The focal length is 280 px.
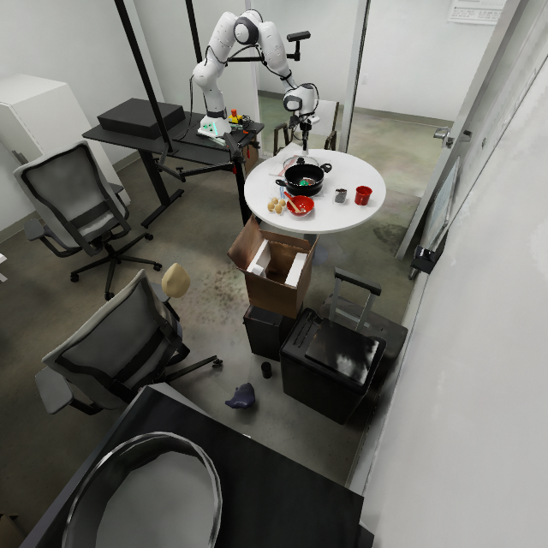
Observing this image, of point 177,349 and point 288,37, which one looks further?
point 288,37

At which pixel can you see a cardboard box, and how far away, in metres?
(287, 266), 1.548 metres

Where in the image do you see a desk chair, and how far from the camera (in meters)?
(115,349), 1.102 meters

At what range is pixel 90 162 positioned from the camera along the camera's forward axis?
1727mm

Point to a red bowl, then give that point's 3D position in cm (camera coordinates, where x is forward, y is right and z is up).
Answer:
[308,205], at (164.5, 20.4, 40.5)

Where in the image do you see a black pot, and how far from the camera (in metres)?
(291, 175), 1.809 metres

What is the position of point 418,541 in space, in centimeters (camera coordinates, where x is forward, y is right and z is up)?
(45.4, 23.4, -43.4)

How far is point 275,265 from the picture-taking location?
5.197 ft

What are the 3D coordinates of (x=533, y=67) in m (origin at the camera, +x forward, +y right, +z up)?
(1.161, 1.075, 0.858)

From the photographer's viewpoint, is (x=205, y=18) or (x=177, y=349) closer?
(x=177, y=349)

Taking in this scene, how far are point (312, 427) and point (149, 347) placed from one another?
0.976 metres

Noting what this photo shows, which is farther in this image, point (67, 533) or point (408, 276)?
point (408, 276)

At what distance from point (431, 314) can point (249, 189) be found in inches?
50.49

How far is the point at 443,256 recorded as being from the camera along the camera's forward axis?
1.300 metres

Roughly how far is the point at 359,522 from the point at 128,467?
1.766 ft

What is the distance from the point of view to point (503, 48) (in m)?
1.812

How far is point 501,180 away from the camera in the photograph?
2.846ft

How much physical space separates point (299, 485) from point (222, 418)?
1.071 m

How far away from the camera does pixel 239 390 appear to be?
1629mm

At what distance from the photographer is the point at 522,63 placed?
1.443m

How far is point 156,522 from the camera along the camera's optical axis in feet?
1.997
